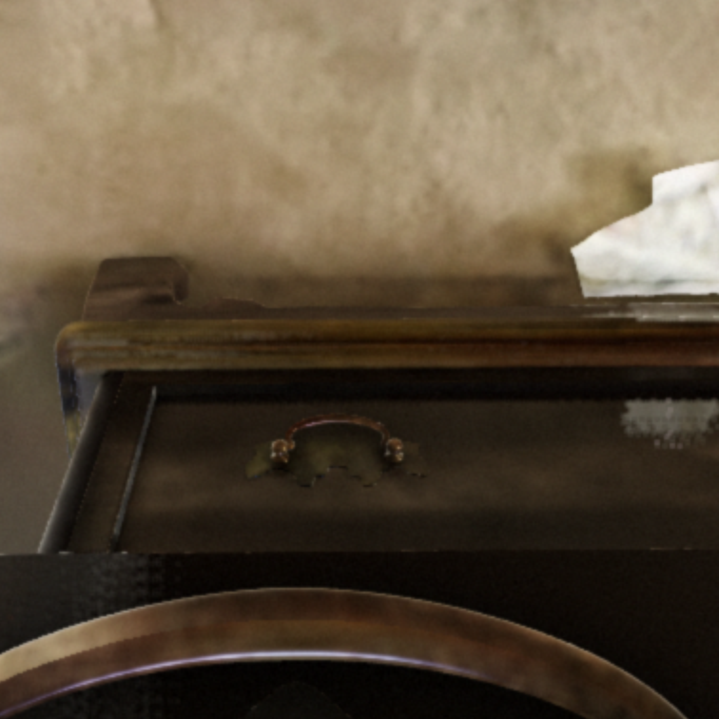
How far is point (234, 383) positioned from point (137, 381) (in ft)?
0.191

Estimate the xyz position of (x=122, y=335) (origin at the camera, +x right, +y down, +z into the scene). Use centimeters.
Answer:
(-14.5, -1.5, 71.5)

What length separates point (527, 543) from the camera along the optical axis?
1.894 feet

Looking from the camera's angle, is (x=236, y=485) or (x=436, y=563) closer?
(x=436, y=563)

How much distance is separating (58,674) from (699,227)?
751 millimetres

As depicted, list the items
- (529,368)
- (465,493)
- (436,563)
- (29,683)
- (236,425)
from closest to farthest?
(29,683), (436,563), (465,493), (236,425), (529,368)

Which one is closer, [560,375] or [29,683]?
[29,683]

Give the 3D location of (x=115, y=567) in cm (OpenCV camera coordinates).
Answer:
(-2.3, 1.9, 11.1)

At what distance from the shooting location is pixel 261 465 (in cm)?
63.3

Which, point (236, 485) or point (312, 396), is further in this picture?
point (312, 396)

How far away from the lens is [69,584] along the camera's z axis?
10.8 centimetres

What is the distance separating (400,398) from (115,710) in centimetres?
60.3

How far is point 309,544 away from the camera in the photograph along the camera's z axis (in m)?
0.575

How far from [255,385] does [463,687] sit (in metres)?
0.605

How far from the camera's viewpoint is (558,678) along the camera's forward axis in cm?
8.2

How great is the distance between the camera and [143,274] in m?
0.776

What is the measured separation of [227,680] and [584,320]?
0.647 metres

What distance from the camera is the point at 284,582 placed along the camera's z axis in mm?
109

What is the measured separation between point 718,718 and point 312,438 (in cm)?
56.4

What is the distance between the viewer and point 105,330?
2.350 feet

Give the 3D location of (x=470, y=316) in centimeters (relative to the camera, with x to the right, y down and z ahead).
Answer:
(7.1, -2.7, 74.9)

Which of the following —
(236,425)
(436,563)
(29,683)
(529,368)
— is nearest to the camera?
(29,683)

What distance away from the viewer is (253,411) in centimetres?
68.3
